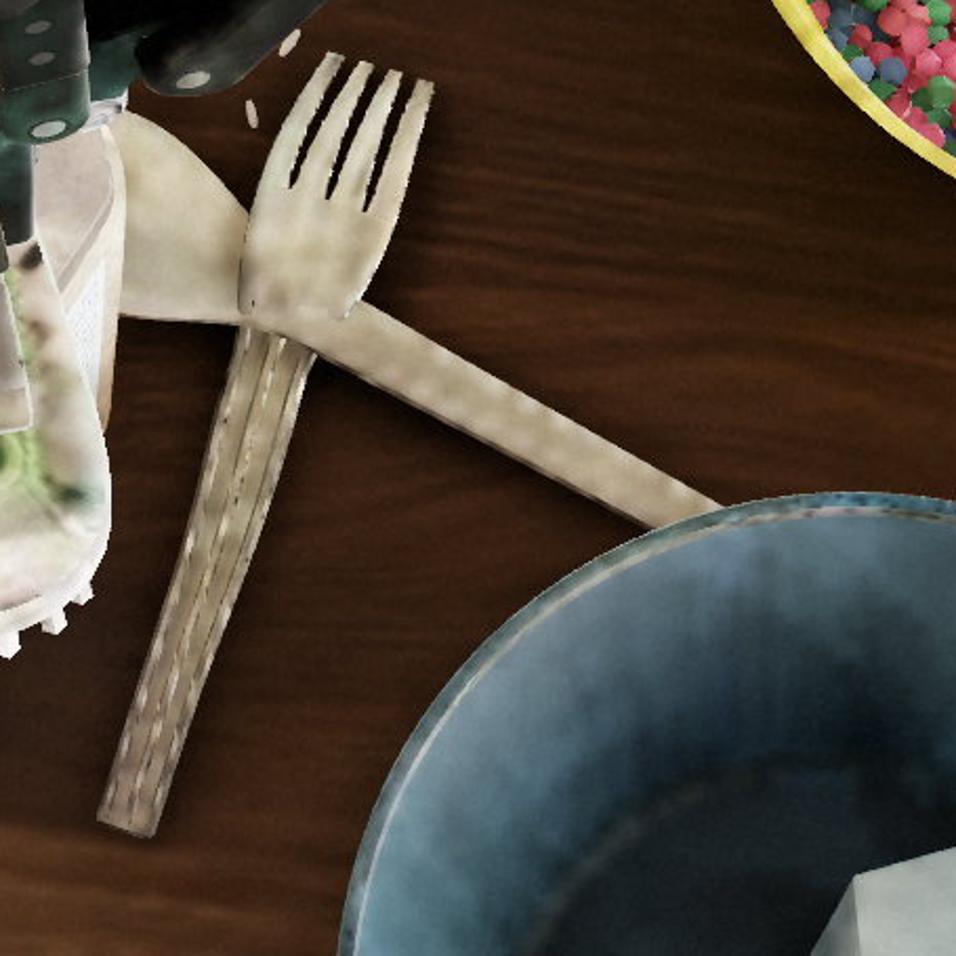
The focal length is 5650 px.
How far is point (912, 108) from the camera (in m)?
0.99
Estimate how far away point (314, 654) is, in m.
0.98
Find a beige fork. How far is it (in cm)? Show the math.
Location: (150, 761)
Opposite edges: (125, 831), (278, 336)
Size in pixels = √((278 − 125)² + (831 − 336)²) = 518 px
Actual size ≈ 9.3 cm
Distance = focal length × actual size ÷ size in pixels = 5650 × 9.3 ÷ 518 = 101.4 cm
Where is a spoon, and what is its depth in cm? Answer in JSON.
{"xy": [167, 190], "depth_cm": 101.0}
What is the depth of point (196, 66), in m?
0.70
